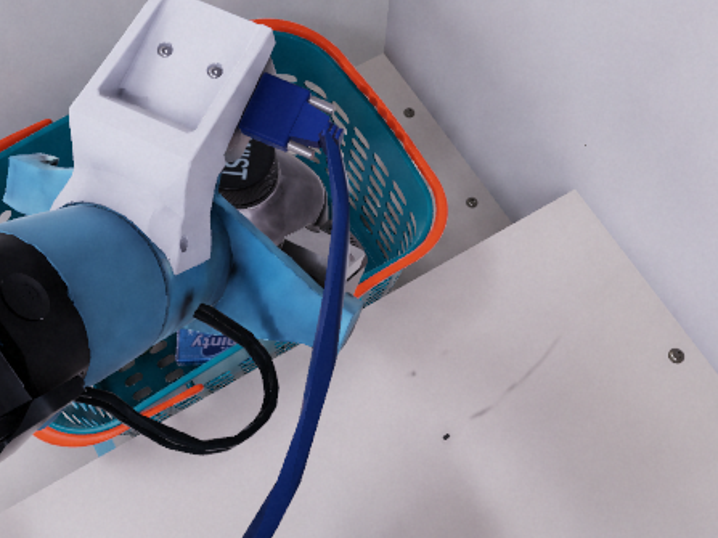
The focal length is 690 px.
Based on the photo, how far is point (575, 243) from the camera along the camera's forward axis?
61.7cm

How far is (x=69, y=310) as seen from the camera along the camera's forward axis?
0.190 metres

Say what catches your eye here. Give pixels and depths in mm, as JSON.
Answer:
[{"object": "teal basket", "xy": [315, 53], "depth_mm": 636}]

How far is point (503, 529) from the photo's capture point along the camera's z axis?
524mm

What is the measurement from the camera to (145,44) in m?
0.243

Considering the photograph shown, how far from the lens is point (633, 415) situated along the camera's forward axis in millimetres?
561

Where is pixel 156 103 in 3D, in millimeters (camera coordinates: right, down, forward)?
(-69, -56, 240)

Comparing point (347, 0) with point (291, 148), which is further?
point (347, 0)

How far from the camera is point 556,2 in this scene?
54.4 centimetres

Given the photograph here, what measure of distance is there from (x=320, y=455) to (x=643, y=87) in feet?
1.190

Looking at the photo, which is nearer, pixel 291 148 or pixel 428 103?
pixel 291 148

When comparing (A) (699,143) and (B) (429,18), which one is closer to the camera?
(A) (699,143)

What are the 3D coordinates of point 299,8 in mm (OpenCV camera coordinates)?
(-60, -261, 718)

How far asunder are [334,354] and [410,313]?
0.376m

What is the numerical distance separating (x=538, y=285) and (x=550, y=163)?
0.421ft

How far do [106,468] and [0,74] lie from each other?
336 mm

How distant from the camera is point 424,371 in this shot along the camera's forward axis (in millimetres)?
569

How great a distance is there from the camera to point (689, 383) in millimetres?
572
